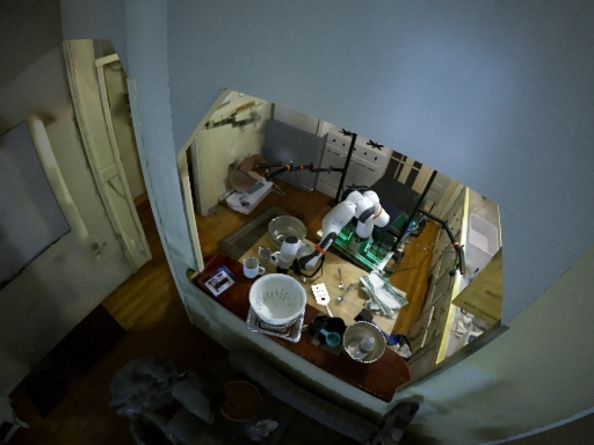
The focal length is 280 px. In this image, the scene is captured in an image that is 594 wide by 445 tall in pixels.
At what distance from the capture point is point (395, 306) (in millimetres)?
1647

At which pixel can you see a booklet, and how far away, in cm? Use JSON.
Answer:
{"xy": [221, 278], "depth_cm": 148.0}

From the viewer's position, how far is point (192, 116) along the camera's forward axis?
807 millimetres

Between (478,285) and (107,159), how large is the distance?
2.54m

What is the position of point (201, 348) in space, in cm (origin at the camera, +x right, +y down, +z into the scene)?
(-82.3, 108.2, 216.9)

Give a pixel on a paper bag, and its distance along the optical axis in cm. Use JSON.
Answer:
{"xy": [246, 175], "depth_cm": 319.4}

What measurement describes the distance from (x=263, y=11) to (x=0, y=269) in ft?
7.30

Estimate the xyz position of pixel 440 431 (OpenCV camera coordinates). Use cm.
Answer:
(86.3, 126.1, 121.7)

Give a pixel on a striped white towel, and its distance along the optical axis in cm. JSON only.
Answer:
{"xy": [369, 284], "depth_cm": 172.0}

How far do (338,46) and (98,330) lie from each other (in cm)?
281.6

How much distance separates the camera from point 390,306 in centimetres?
164.5

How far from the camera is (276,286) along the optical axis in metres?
1.40

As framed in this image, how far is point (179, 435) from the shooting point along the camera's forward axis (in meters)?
1.29

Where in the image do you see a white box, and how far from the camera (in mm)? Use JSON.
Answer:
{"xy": [247, 204], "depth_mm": 3335}

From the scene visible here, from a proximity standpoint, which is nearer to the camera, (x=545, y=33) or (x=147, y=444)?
(x=545, y=33)

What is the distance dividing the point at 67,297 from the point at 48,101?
5.355 feet

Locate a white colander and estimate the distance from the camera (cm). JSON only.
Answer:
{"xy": [272, 283], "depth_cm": 138.2}

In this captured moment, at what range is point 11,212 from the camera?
1.15 m

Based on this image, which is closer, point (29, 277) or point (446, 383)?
point (446, 383)

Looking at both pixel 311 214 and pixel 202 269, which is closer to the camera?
pixel 202 269

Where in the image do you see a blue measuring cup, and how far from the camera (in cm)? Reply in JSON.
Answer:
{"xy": [319, 325], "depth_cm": 131.3}

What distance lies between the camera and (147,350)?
2.04m

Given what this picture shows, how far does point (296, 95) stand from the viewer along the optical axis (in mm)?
592
